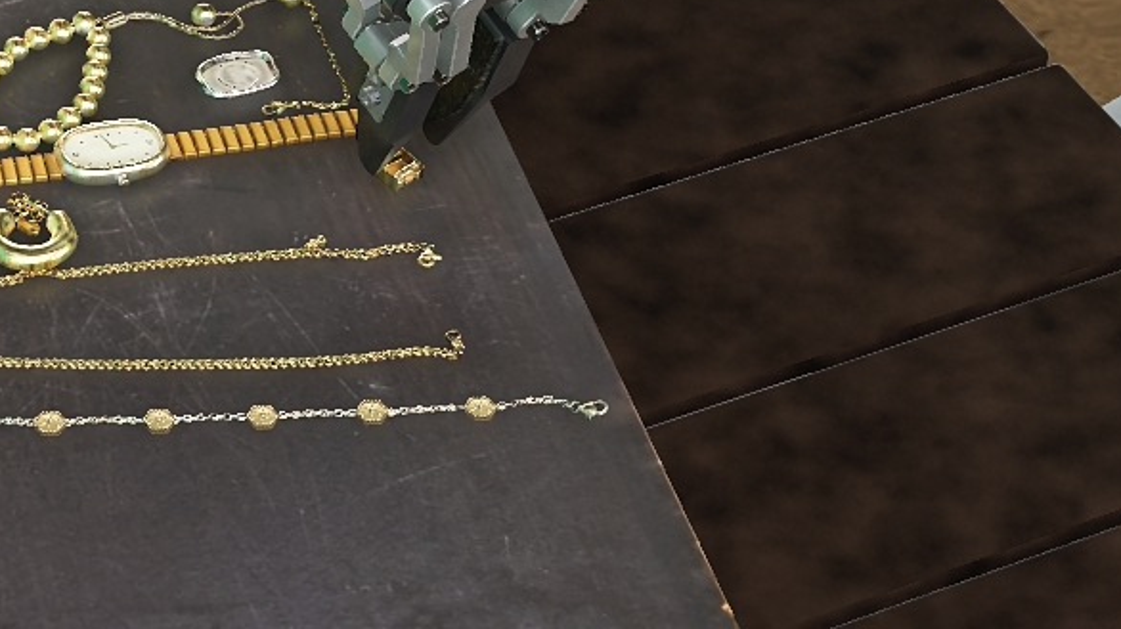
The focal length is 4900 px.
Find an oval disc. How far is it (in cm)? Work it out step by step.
Location: (232, 81)
Endpoints: (199, 82), (275, 66)
Span in pixels = sqrt((275 - 199)^2 + (82 - 66)^2) = 78 px
Real span ≈ 2.2 cm
Distance from the camera = focal length * real span / span in pixels = 4900 * 2.2 / 78 = 138.2 cm
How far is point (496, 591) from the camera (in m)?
1.217
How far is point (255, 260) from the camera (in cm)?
130.8
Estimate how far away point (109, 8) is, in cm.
138.7
